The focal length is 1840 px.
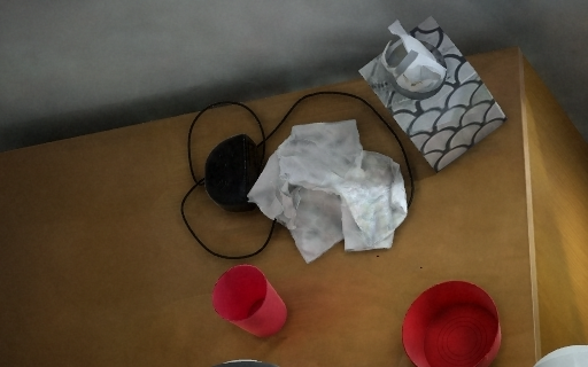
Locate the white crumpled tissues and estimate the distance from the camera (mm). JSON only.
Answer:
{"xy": [345, 182], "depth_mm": 2317}

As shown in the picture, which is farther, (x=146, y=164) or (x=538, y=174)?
(x=146, y=164)

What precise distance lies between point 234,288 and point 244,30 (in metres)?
0.35

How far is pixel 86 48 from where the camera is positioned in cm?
246.2

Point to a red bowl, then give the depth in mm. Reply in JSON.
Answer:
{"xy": [461, 321], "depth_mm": 2223}

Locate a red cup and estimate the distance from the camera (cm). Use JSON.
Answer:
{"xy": [256, 306], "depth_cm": 234.8}

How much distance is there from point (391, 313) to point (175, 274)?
12.54 inches

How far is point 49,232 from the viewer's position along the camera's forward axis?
99.72 inches

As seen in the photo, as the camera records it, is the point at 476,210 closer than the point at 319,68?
Yes

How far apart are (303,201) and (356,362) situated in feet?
0.76

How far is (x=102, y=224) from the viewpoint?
2.50m

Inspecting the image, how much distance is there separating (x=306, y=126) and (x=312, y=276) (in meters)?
0.20

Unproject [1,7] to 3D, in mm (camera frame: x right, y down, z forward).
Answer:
(-377, -228, 2371)

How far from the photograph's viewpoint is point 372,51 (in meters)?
2.46

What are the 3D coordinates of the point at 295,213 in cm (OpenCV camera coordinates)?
(0.2, 3.8, 230.6)

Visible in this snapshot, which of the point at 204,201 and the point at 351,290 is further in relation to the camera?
the point at 204,201

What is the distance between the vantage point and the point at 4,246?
8.382ft

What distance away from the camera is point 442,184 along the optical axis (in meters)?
2.32

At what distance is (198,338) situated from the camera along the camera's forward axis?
2364 millimetres

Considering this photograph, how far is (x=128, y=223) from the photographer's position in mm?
2486

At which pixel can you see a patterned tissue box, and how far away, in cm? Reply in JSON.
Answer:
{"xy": [409, 82], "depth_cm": 218.6}
